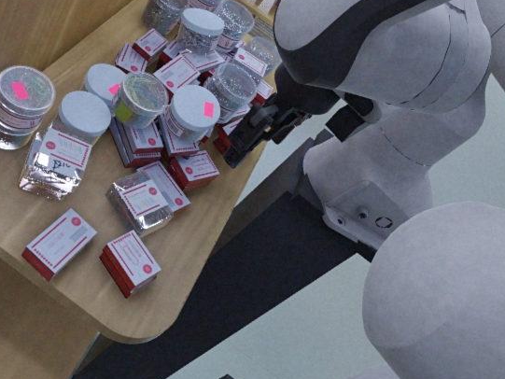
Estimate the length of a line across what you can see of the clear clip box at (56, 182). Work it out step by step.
Real size ≈ 5.0 cm
Opposite edges: (30, 168), (72, 191)
Size in pixels = sqrt((72 - 30)^2 + (191 - 168)^2) = 48 px
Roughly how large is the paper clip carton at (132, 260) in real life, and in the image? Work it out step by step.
Real size ≈ 5.4 cm
Opposite edges: (117, 238), (146, 281)
Size in pixels = sqrt((146 - 117)^2 + (281 - 238)^2) = 52 px
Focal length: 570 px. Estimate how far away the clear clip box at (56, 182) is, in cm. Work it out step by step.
Distance = focal length * real size / size in pixels = 570 * 5.0 / 48 = 59.4 cm
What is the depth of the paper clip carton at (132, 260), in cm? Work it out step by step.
Distance = focal length * real size / size in pixels = 570 * 5.4 / 52 = 59.2 cm
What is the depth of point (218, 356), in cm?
166.6
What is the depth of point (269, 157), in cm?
234.9
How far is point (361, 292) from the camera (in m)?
2.10
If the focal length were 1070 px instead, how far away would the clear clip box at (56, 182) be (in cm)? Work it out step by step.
Distance = focal length * real size / size in pixels = 1070 * 5.0 / 48 = 111.5 cm
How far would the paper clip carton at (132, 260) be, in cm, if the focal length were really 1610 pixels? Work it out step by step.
Distance = focal length * real size / size in pixels = 1610 * 5.4 / 52 = 167.2 cm
